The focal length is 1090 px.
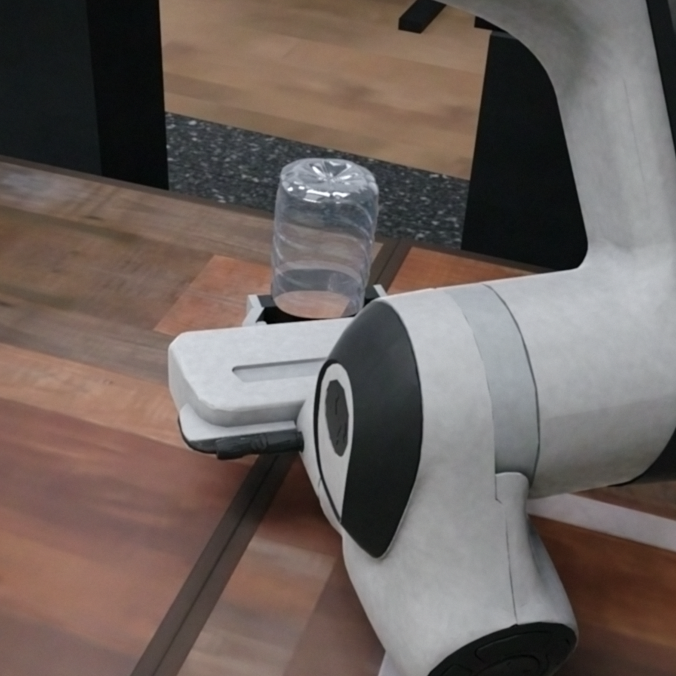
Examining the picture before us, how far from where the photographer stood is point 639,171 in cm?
44.1

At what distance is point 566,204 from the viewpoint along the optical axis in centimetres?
91.9

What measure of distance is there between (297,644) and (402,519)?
15.4cm

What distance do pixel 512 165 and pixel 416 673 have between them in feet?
1.835

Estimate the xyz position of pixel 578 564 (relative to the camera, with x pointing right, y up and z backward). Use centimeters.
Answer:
(13.5, -12.7, -60.9)

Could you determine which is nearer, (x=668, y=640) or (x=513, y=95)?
(x=668, y=640)

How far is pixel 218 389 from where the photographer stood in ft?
1.865

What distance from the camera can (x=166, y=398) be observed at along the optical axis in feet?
2.318

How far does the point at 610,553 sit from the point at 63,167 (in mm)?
688

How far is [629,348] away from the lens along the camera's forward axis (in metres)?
0.433

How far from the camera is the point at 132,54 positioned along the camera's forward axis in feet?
3.494

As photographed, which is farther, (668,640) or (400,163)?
(400,163)

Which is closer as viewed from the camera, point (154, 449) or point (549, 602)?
point (549, 602)

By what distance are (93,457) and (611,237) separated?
1.140 feet

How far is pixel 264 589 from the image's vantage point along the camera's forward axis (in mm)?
584

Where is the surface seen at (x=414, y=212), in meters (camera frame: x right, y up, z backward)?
(0.161, 0.262, -2.273)

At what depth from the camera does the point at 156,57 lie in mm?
1116

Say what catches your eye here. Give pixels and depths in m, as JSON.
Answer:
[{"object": "water bottle", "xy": [322, 202], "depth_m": 0.607}]
